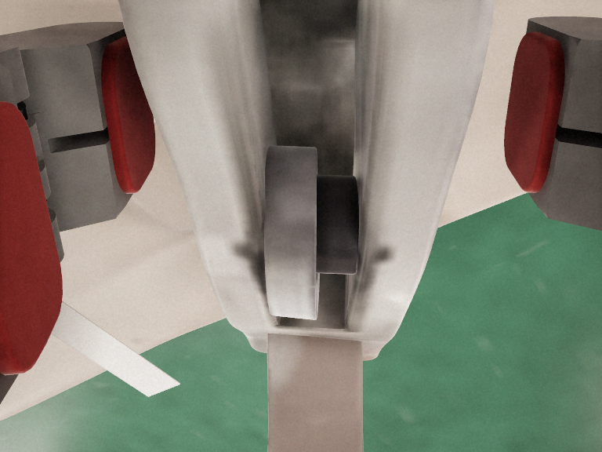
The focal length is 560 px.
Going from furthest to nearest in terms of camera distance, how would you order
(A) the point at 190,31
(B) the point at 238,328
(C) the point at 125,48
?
(B) the point at 238,328
(C) the point at 125,48
(A) the point at 190,31

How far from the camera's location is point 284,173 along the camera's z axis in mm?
131

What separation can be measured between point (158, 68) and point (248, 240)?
5.2 cm

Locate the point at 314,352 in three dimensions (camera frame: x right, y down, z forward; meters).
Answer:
(0.005, 0.050, 0.220)

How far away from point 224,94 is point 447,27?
37 mm

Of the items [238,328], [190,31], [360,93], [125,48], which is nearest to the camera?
[190,31]

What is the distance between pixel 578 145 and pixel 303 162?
5.9cm

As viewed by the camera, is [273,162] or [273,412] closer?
[273,162]

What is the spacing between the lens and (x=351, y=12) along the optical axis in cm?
15.1

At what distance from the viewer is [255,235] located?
5.11 inches

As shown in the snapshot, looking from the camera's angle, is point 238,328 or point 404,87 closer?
point 404,87

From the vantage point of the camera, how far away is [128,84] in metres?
0.116

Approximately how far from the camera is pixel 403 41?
84 mm

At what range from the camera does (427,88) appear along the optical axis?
0.090m

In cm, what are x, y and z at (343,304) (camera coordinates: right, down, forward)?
(1.6, 2.9, 20.7)

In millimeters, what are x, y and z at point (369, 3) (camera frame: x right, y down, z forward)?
(13, -41, 102)

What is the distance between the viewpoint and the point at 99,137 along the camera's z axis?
112 millimetres

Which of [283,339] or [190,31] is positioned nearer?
[190,31]

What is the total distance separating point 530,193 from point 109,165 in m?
0.088

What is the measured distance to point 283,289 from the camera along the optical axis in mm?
132

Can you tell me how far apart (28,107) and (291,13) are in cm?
7.9

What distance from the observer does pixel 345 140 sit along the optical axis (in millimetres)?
193
